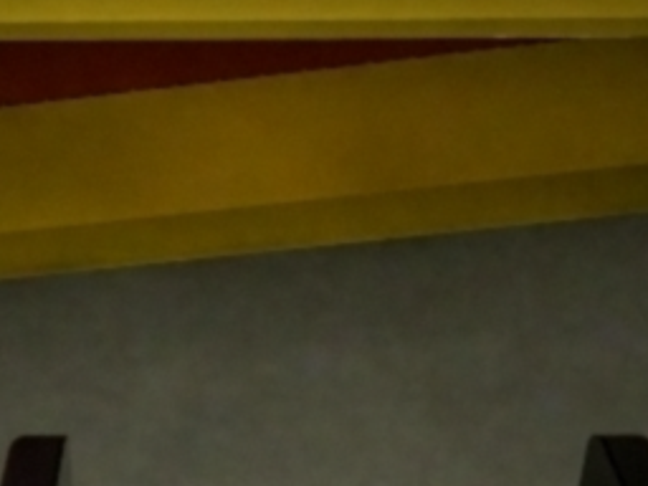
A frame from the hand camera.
Is the spot at pixel [140, 342] or the spot at pixel [408, 120] the nearer one?
A) the spot at pixel [140, 342] B) the spot at pixel [408, 120]
B)
Which is the closer of the two, the spot at pixel [378, 484] or the spot at pixel [464, 74]?
A) the spot at pixel [464, 74] B) the spot at pixel [378, 484]
A)
Hey, which is nearer the camera, the spot at pixel [482, 358] or the spot at pixel [26, 256]?
A) the spot at pixel [26, 256] B) the spot at pixel [482, 358]
A)
